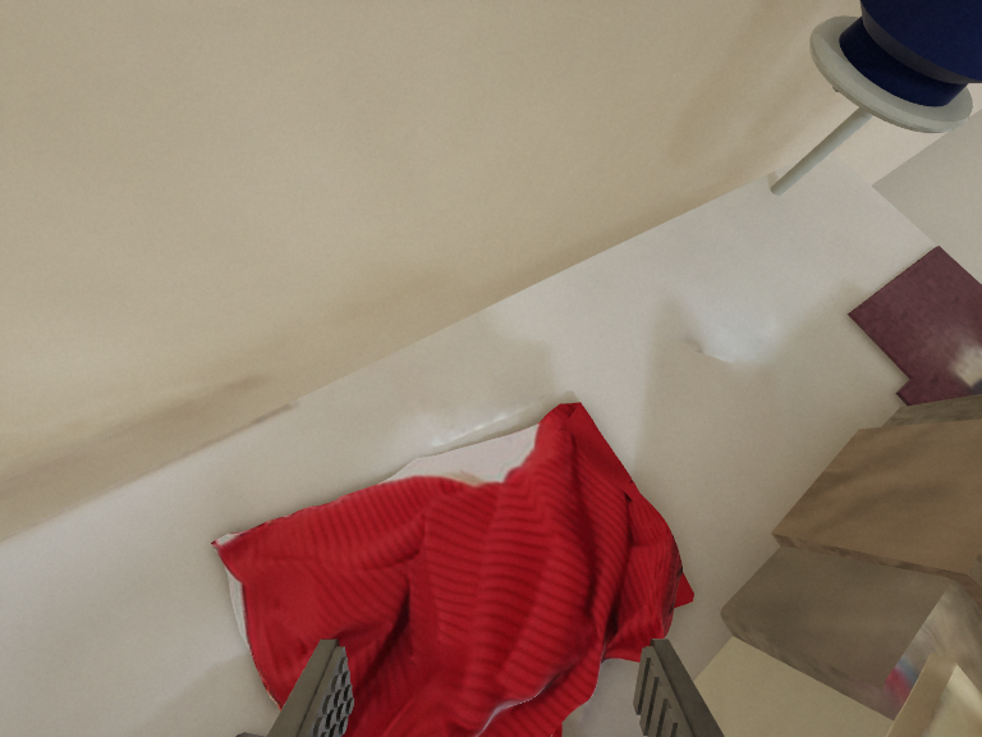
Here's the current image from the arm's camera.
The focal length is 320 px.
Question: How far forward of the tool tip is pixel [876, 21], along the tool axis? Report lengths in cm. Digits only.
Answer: 9

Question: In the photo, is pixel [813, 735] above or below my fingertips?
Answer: below

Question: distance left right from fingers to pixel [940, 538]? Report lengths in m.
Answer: right: 0.22

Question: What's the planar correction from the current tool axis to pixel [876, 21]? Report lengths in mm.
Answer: right: 162 and up: 211

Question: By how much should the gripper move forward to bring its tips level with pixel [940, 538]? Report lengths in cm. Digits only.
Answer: 5

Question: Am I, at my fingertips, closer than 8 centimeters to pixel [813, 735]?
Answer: no

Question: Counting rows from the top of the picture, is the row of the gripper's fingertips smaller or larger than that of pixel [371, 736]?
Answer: smaller

